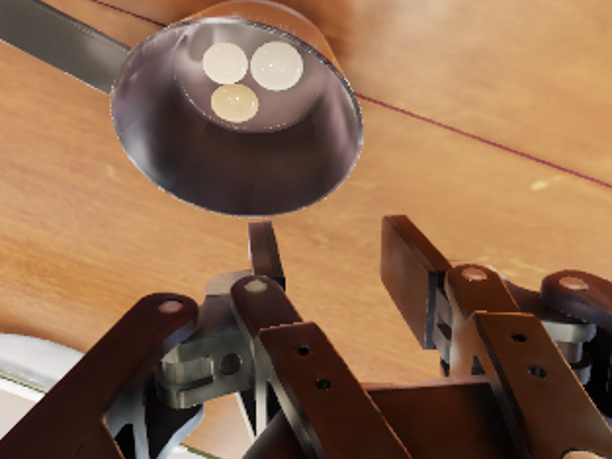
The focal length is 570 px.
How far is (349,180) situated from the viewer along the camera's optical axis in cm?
26.5

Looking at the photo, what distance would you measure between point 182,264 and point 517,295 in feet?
0.708

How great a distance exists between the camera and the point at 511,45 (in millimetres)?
212

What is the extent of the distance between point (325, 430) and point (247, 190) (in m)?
0.157

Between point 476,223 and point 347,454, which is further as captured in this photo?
point 476,223

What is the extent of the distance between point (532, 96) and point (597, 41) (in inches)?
1.11

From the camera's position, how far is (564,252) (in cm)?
28.7

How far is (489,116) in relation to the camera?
235mm

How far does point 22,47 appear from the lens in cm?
18.3

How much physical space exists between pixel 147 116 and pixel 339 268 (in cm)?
13.7

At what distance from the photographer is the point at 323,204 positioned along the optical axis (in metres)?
0.277

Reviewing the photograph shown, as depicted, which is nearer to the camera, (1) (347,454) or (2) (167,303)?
(1) (347,454)

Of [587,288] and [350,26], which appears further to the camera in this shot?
[350,26]

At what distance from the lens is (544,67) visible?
8.58 inches

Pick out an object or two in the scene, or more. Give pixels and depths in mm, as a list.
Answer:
- dark measuring cup [268, 151]: 238 mm
- small white disc [225, 59]: 212 mm

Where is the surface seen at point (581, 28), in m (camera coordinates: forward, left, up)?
(0.206, -0.096, 0.072)

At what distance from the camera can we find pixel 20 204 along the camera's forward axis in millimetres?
295

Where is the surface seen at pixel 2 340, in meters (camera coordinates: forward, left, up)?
(0.371, 0.203, -0.074)
